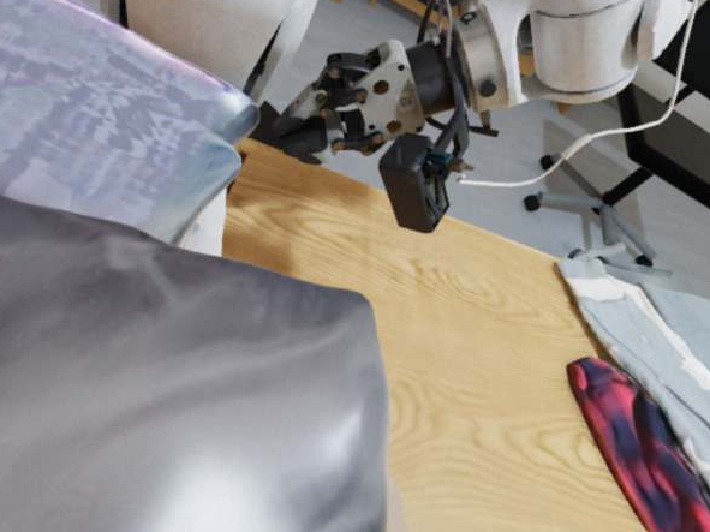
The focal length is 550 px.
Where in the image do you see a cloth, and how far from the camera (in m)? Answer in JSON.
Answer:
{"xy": [680, 347], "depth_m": 0.727}

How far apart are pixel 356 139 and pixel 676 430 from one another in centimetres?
47.2

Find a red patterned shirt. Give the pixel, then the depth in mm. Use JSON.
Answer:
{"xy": [610, 394], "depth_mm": 617}

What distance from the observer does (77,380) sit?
193 millimetres

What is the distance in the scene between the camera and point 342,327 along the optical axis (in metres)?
0.26

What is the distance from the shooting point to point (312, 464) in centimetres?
22.4

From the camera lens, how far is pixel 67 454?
0.18 m

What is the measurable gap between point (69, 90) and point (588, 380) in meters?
0.58

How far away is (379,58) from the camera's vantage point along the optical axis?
1.444 feet

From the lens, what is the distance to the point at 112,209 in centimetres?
35.1

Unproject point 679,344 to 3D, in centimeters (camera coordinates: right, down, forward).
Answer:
(41.2, 9.9, 73.2)

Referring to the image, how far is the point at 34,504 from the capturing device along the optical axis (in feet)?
0.56

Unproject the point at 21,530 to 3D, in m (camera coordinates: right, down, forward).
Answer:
(-0.104, 0.082, 0.166)

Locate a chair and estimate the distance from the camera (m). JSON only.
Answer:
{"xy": [642, 149], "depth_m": 1.838}

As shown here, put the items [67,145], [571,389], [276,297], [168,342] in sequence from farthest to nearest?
[571,389] > [67,145] > [276,297] > [168,342]

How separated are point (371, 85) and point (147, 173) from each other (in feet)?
0.60

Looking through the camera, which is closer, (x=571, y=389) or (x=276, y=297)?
(x=276, y=297)

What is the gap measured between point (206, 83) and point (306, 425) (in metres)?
0.35

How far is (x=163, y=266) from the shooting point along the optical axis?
0.23 meters

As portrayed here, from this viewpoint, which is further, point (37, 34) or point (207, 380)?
point (37, 34)
